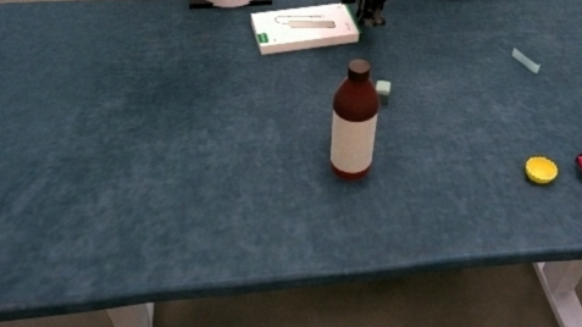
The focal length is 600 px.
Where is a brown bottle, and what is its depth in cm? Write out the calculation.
Position in the image: (347, 136)
Endpoints: (332, 128), (375, 129)
Apparent span = sqrt((375 - 332)^2 + (129 - 128)^2) = 43 px
Real span: about 6.2 cm
Depth = focal length * real span / apparent span = 600 * 6.2 / 43 = 86.5 cm
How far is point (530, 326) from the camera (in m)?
1.568
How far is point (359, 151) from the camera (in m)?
0.865
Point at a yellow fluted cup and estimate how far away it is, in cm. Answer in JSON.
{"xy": [543, 167], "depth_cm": 94.2}
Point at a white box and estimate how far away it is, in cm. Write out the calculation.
Position in the image: (333, 27)
Endpoints: (255, 34), (356, 20)
Apparent span = sqrt((356 - 255)^2 + (34 - 20)^2) = 102 px
Real span: about 20.3 cm
Depth = focal length * real span / apparent span = 600 * 20.3 / 102 = 119.4 cm
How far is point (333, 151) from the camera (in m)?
0.888
